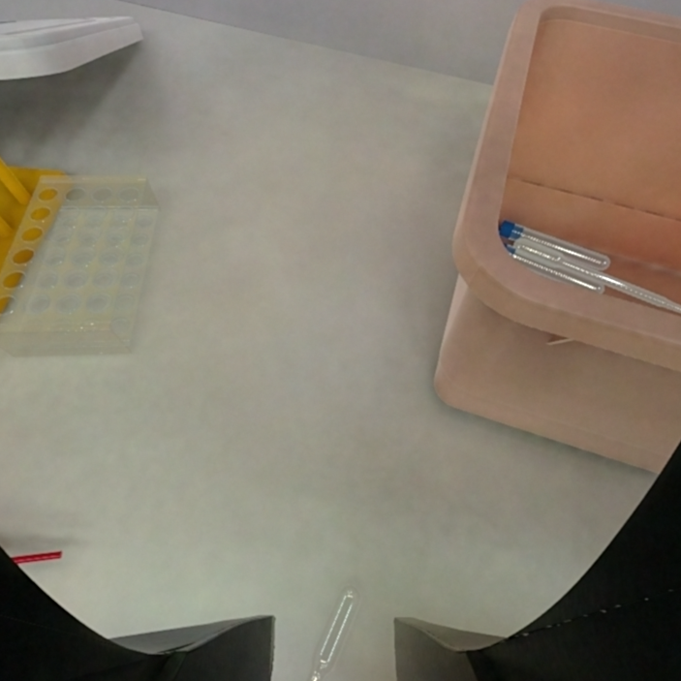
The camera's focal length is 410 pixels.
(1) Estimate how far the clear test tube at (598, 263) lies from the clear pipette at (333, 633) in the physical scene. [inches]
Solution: 11.8 inches
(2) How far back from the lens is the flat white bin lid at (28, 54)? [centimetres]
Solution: 22.9 centimetres
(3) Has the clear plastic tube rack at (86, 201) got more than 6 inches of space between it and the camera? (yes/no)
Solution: yes
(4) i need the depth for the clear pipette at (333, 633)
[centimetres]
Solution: 18.9 centimetres
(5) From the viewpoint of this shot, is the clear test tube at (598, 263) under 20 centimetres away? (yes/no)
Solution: no
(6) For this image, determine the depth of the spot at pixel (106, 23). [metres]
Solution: 0.338 metres
